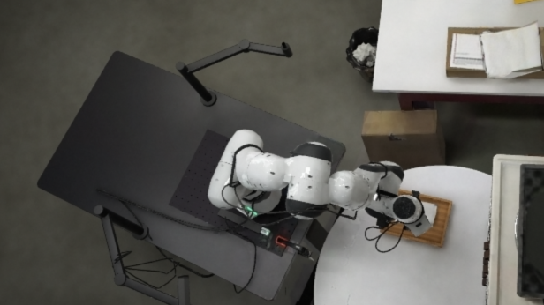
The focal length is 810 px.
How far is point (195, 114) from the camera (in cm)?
303.2
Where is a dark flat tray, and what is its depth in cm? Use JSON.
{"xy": [540, 244], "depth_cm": 181.3}
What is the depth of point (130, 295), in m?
3.81
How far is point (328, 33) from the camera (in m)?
4.14
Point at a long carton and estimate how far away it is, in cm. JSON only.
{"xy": [465, 73], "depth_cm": 308.6}
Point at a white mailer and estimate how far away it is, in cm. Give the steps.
Pixel: (502, 46)
Opposite edges: (484, 58), (539, 45)
Size in pixels = sqrt((539 - 484)**2 + (58 - 45)**2) = 57 px
True size ~ 20.7 cm
Depth = focal length * true size / size in pixels = 810 * 20.7 / 57 = 294.2 cm
